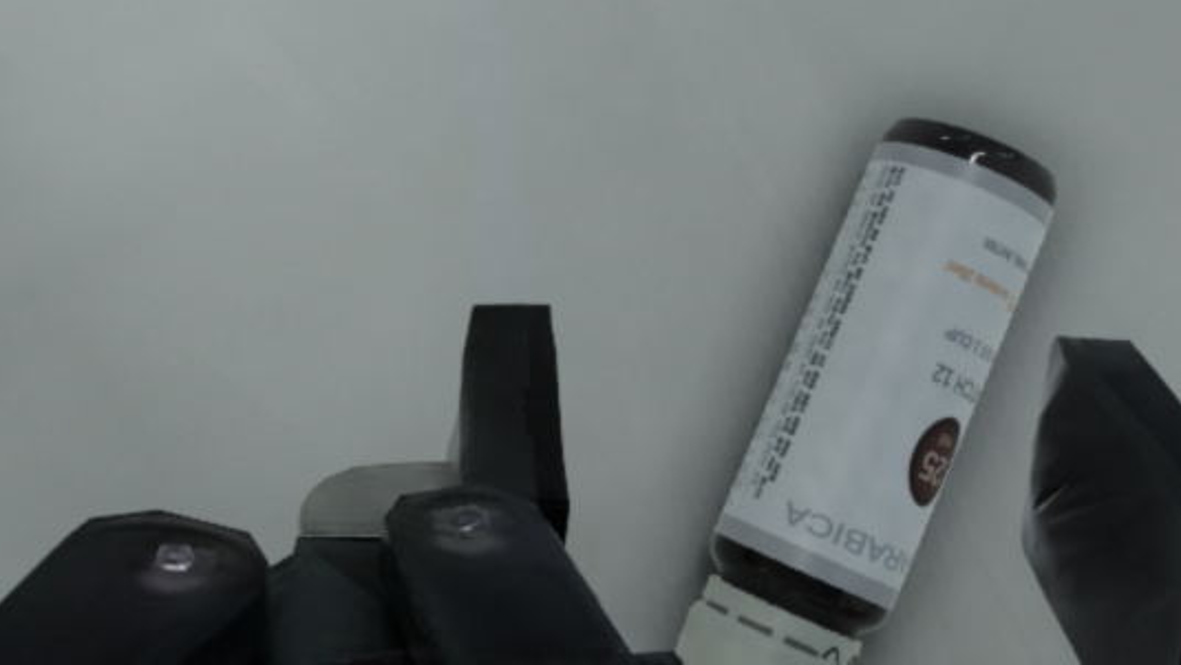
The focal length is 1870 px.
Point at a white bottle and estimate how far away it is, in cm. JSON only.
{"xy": [850, 465], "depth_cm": 22.9}
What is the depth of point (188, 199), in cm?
25.6
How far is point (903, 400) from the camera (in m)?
0.230
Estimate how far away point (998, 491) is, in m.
0.253
